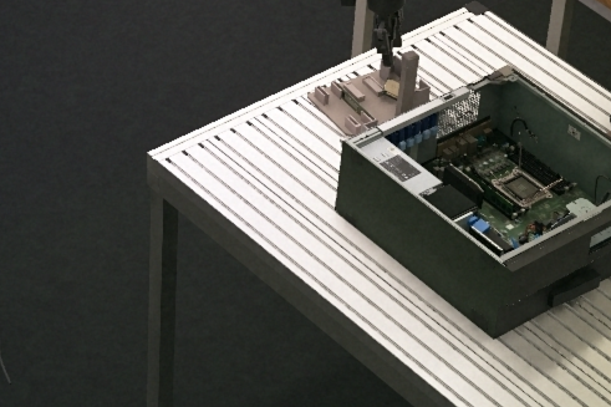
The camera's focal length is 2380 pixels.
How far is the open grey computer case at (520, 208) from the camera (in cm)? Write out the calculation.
Actual span: about 48.5 cm
Edges: (402, 113), (606, 278)
Span in pixels = sqrt((606 - 402)^2 + (278 - 113)^2) = 262 px
Depth = focal length * actual span / span in pixels = 2380 * 48.5 / 262 = 440.6 cm
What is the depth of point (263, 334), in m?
5.367
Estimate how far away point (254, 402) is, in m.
5.195
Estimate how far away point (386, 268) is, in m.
4.368
